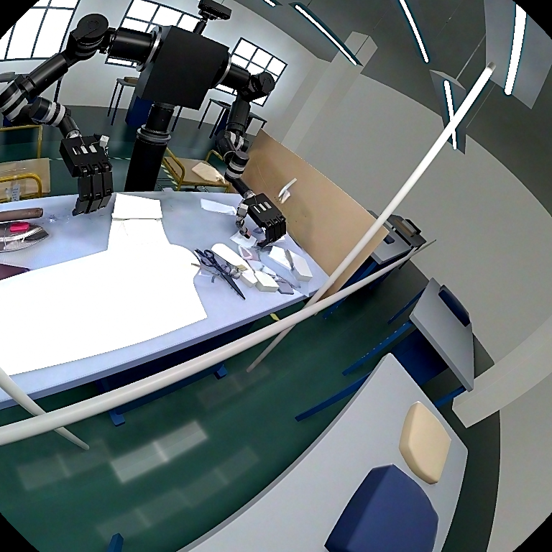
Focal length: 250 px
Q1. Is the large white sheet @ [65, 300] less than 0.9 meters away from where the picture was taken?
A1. yep

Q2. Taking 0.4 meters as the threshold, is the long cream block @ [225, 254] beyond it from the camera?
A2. yep

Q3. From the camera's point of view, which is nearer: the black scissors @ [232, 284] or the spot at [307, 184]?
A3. the black scissors @ [232, 284]

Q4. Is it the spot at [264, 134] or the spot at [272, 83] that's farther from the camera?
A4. the spot at [264, 134]

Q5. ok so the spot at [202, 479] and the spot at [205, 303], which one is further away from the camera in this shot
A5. the spot at [202, 479]

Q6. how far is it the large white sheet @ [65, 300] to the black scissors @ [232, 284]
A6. ~0.522 meters

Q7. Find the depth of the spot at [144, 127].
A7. ~0.916 meters

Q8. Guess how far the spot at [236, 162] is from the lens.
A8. ~0.953 meters

